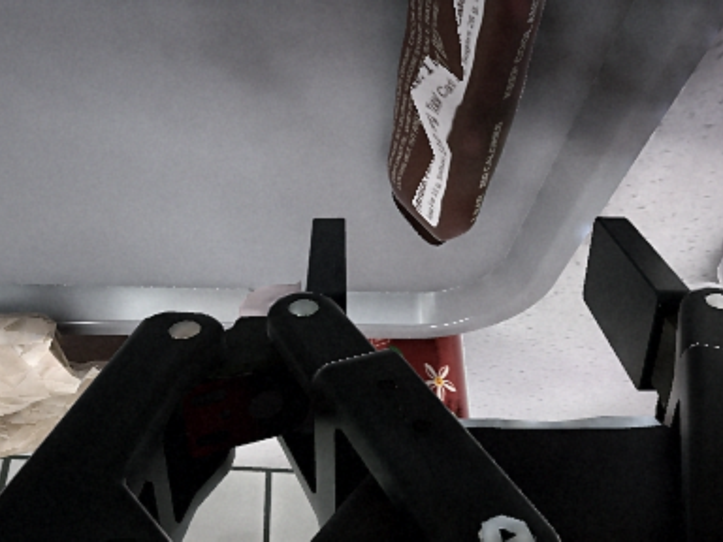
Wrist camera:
(1) How far back from the lens is the candy bar at (443, 187) (centimetres)? Round it.
Solution: 23 cm, roughly.
(2) Which is further into the scene, the surface at (569, 403) or the surface at (575, 352)?
Solution: The surface at (569, 403) is further away.
(3) depth of the surface at (450, 497)
In centimetres, please. Round it.
Solution: Roughly 8 cm.
(4) So is the surface at (460, 428) further from the camera than 5 cm, would you say?
Solution: yes
(5) Guess how far the surface at (462, 258) is from the lens. In centimetres, please. Round it.
Solution: 33 cm.
(6) Tell me which of the surface at (490, 286) and the surface at (646, 275) sits nearer to the lens.
Solution: The surface at (646, 275) is nearer the lens.
(7) I'm wondering how far the surface at (490, 286) is from the surface at (646, 275). In centimetres, please. Round it.
Solution: Just about 21 cm.
